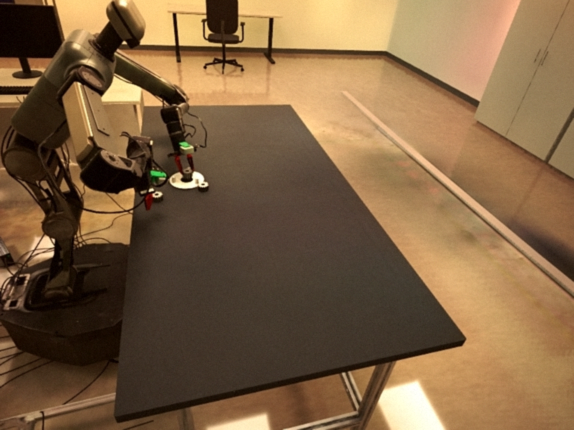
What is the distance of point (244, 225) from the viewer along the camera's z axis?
132.6cm

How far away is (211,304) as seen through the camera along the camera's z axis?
3.385 ft

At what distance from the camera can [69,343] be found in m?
1.576

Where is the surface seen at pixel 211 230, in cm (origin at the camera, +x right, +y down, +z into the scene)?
(-26.6, 5.4, 129.0)

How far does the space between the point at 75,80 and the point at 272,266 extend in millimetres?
773

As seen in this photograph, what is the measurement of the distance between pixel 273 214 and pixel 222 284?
0.394 metres

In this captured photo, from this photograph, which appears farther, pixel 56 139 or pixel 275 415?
pixel 275 415

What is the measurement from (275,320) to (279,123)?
1.363m

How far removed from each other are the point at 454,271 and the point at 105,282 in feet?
7.139

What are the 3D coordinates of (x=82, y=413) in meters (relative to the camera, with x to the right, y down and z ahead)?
(-0.894, 0.871, 1.609)

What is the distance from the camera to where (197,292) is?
1062 mm

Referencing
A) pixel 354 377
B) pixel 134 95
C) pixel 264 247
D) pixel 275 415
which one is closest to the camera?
pixel 264 247

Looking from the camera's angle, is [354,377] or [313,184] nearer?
[313,184]

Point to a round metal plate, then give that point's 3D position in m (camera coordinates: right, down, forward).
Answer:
(173, 181), at (-0.463, -0.135, 1.494)

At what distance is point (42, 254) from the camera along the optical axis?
235.5 cm

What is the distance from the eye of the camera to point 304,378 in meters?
0.895

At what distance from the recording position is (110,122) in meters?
2.378

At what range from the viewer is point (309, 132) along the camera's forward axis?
2.034 m
